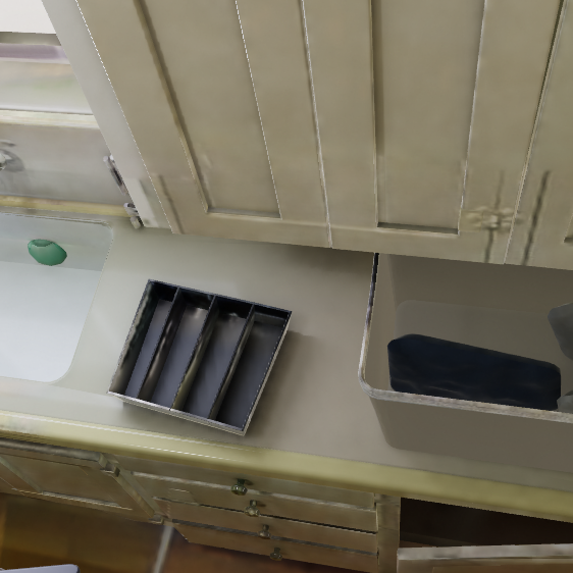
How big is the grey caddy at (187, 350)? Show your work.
Physical size ≈ 24.3 cm
Edges: (128, 333), (269, 374)
Size in the image = √((269 − 128)² + (374 − 333)²) = 147 px
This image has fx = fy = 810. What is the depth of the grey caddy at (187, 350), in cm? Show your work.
Depth = focal length × physical size / size in the image = 810 × 24.3 / 147 = 133.9 cm
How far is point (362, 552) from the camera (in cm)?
169.5
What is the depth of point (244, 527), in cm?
169.4
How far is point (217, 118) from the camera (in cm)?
86.3
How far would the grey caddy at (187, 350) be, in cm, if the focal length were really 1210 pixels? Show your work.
Depth = focal length × physical size / size in the image = 1210 × 24.3 / 147 = 200.0 cm
